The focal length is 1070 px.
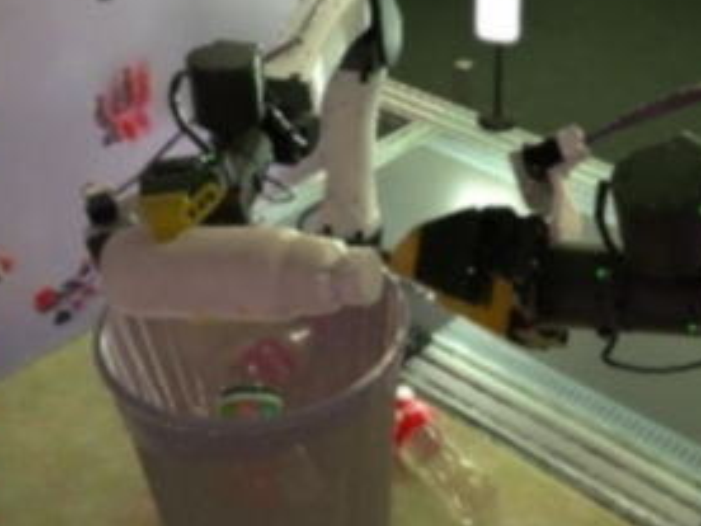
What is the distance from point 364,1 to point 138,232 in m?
0.437

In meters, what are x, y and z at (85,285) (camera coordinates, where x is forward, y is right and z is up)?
(1.461, -0.343, -0.030)

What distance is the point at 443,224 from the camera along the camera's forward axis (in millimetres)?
656

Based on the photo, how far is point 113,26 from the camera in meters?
1.347

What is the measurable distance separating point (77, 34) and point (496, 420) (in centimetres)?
67.0

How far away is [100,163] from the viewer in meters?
1.408

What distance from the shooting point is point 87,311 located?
1479mm

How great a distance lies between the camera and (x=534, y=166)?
680 mm

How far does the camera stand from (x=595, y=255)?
0.649 metres

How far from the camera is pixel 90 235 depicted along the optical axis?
857 millimetres

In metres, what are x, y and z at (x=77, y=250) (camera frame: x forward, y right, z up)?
(1.432, -0.345, 0.016)

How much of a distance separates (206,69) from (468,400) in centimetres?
55.1

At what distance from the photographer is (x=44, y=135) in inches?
52.62

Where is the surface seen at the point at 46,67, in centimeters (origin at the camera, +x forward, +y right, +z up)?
(130.5, -34.8, 22.7)

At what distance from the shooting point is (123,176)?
1.440 m
